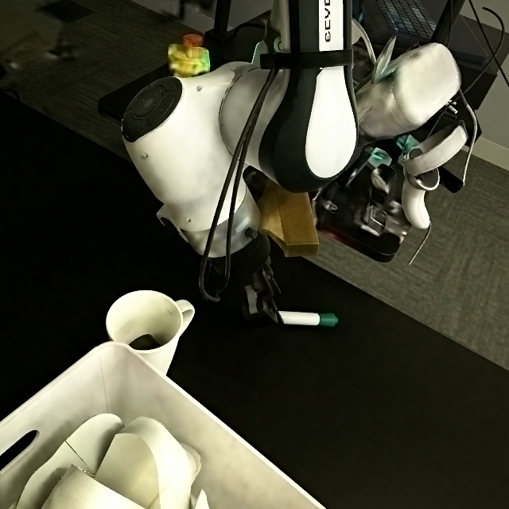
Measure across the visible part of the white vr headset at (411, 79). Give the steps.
Physical span ≈ 15.0 cm
Edge pixels: (359, 82), (461, 78)
Span in pixels = √((461 - 359)² + (82 - 78)²) = 102 px
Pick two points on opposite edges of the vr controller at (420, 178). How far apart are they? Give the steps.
Physical span ≈ 14.3 cm
Edge pixels: (405, 214), (443, 128)
Span in pixels = √((443 - 405)² + (214 - 128)²) = 94 px
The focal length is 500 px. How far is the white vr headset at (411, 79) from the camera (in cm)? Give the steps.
Depth = focal length × physical span / span in pixels = 500 × 15.0 / 102 = 73.5 cm
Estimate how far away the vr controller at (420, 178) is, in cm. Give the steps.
Depth = focal length × physical span / span in pixels = 500 × 14.3 / 94 = 76.1 cm
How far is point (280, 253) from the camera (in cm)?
79.9
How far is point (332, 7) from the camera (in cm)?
39.3
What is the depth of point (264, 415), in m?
0.608
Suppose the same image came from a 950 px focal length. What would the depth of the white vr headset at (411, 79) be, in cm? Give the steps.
Depth = focal length × physical span / span in pixels = 950 × 15.0 / 102 = 139.7 cm
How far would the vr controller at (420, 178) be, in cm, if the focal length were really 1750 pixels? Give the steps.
Depth = focal length × physical span / span in pixels = 1750 × 14.3 / 94 = 266.2 cm
